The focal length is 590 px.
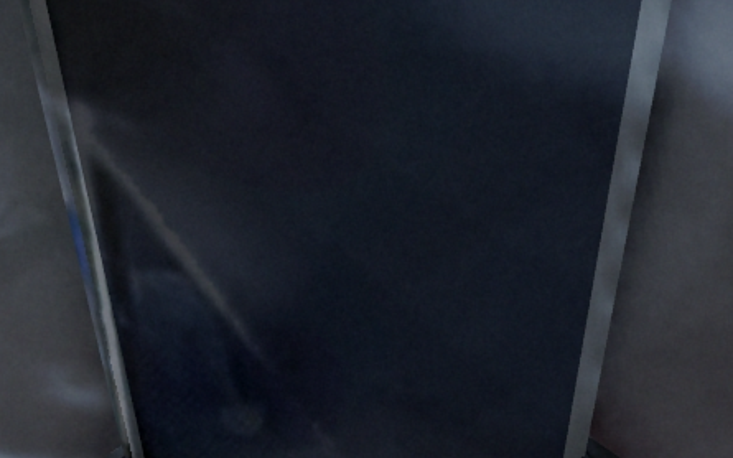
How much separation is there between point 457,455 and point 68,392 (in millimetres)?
70

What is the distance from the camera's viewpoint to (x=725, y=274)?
0.080m

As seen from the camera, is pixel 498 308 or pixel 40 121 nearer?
pixel 498 308

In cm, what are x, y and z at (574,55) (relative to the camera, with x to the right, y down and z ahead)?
(2.3, -2.0, 6.7)

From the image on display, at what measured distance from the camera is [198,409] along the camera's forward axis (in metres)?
0.086

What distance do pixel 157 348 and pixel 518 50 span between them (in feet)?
0.202

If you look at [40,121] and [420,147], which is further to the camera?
[40,121]

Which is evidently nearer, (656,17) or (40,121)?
(656,17)

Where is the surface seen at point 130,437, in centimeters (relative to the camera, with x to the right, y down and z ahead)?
(-3.6, 3.2, 8.9)

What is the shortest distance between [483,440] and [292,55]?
0.201ft

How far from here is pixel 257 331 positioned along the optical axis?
0.081 meters

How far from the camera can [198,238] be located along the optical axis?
3.01 inches

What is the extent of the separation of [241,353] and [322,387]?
0.013m

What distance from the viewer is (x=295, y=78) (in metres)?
0.069

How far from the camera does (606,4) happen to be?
2.57 inches

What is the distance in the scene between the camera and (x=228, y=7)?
6.7 centimetres

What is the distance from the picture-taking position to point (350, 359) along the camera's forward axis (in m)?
0.083

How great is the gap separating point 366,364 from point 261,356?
0.015 m

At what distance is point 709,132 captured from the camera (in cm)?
7.4

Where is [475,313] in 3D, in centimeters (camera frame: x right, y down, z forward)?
(1.5, 1.2, 7.9)

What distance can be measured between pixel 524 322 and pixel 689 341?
27 mm
